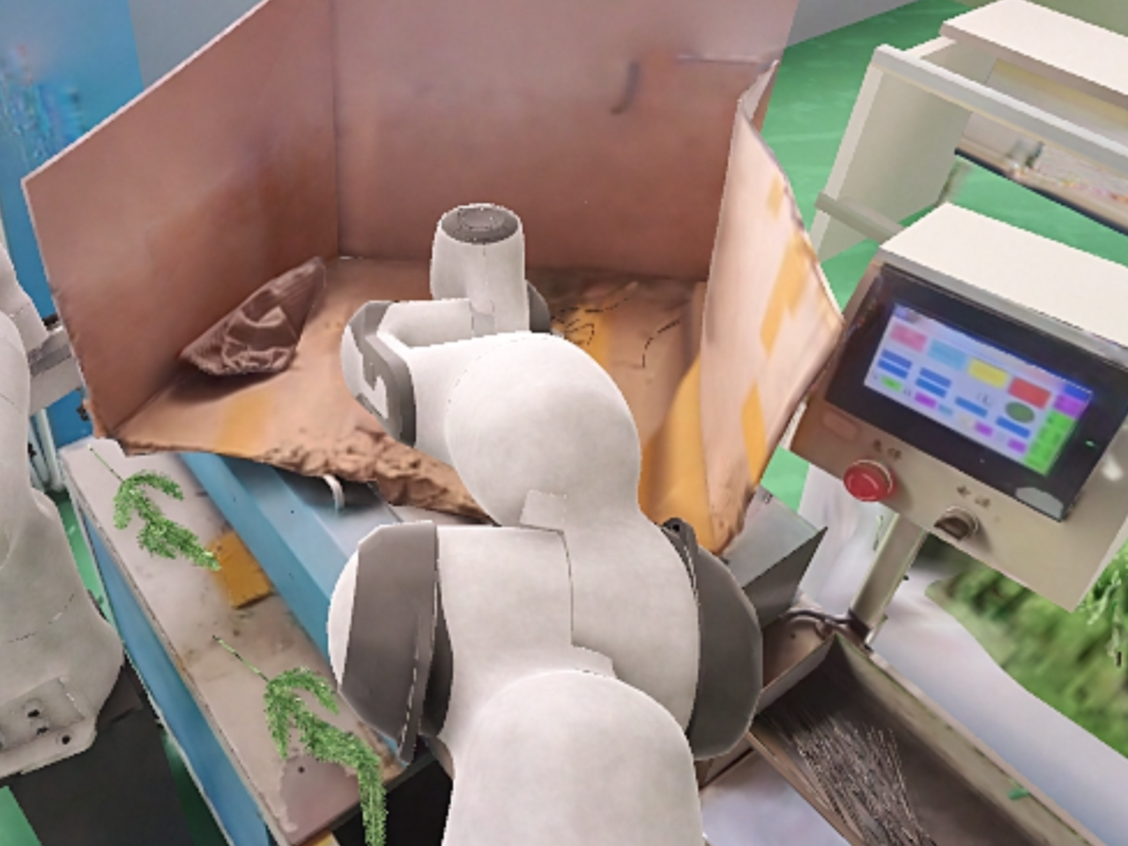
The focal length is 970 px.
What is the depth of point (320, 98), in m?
1.147
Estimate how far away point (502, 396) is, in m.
0.522
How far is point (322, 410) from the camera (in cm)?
109.3
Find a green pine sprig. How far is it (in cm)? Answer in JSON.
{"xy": [336, 745], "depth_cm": 92.9}
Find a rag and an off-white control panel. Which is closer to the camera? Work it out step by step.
Rag: pixel (262, 322), depth ≈ 115.4 cm
Off-white control panel: pixel (976, 322), depth ≈ 76.8 cm
Compare the depths: 76.8 < 115.4
Closer to the camera: off-white control panel
